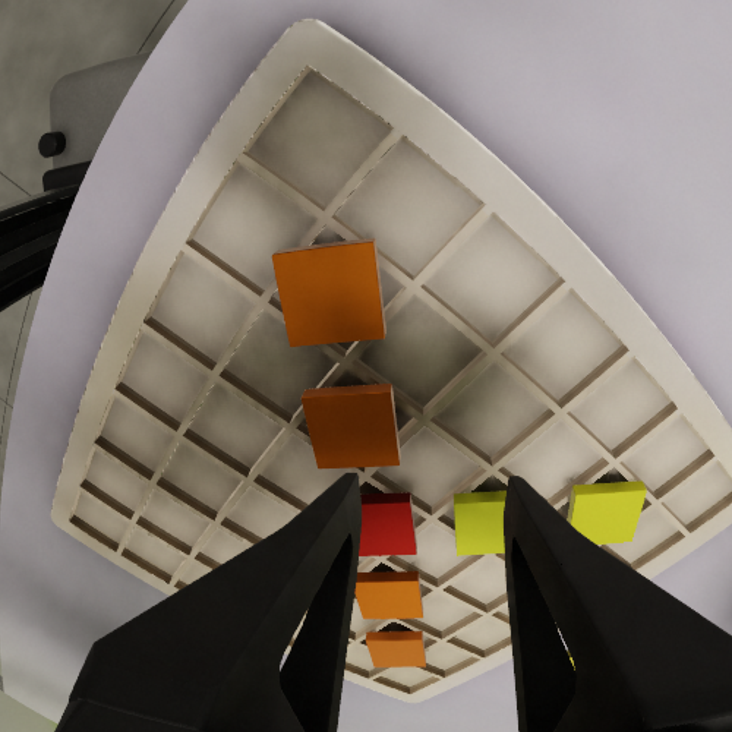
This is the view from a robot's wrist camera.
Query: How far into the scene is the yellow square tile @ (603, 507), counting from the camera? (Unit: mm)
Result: 143
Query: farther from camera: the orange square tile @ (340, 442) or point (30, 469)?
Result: point (30, 469)
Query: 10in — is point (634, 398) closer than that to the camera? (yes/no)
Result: Yes.
